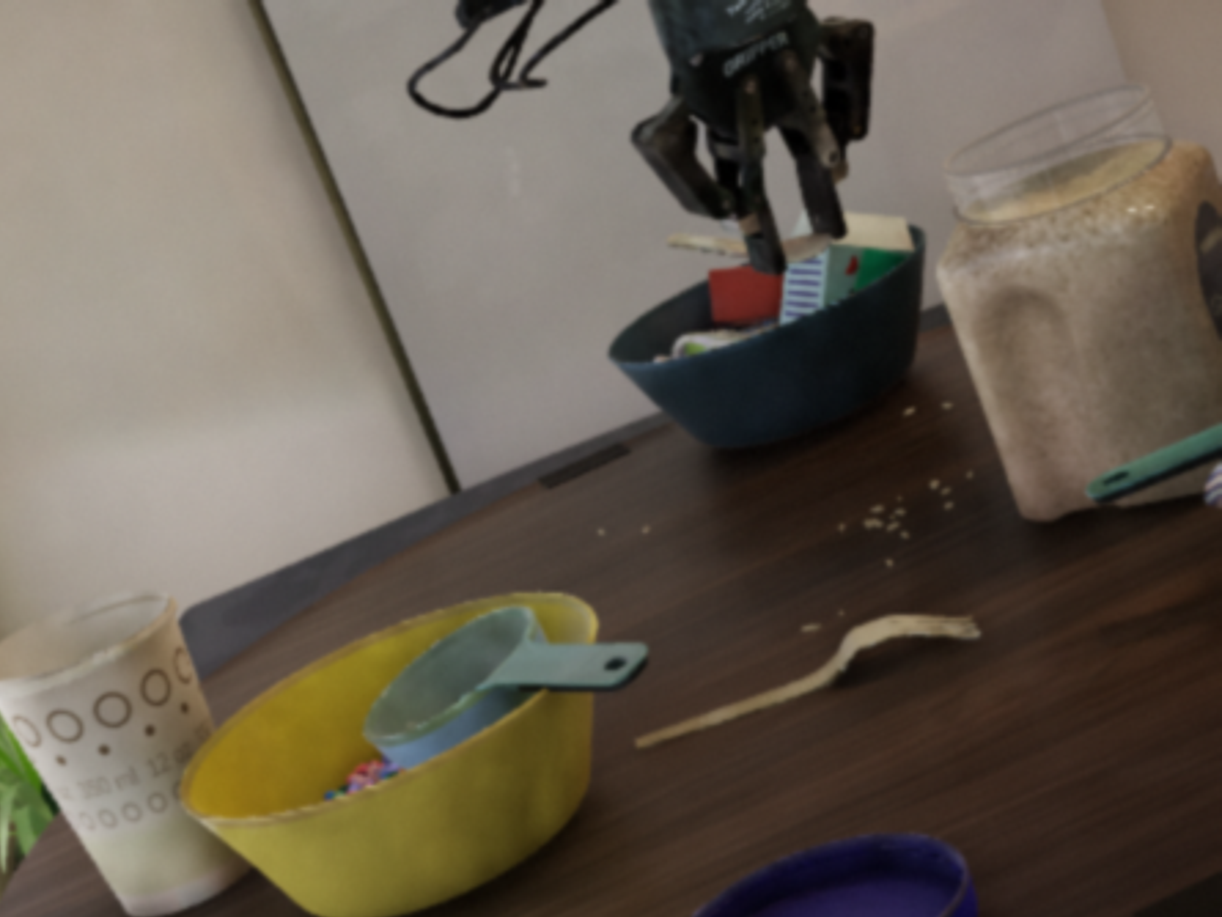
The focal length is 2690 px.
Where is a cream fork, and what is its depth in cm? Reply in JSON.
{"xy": [943, 627], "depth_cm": 105.4}
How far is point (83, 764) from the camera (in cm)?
109.0
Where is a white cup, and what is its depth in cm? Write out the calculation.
Location: (67, 695)
Endpoints: (66, 609), (159, 915)
Size in the image = sqrt((159 - 66)^2 + (915 - 609)^2) = 320 px
Real size: about 13.8 cm
Distance from the camera = focal length * real size / size in the image = 2690 * 13.8 / 320 = 116.0 cm
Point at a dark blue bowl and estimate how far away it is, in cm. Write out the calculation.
Location: (819, 355)
Endpoints: (639, 388), (919, 312)
Size in the image = sqrt((919 - 639)^2 + (388 - 312)^2) = 290 px
Real size: about 14.7 cm
Distance from the camera = focal length * real size / size in the image = 2690 * 14.7 / 290 = 136.4 cm
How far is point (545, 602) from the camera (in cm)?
108.7
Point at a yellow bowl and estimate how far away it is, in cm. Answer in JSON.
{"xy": [451, 841], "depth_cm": 98.7}
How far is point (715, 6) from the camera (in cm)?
126.8
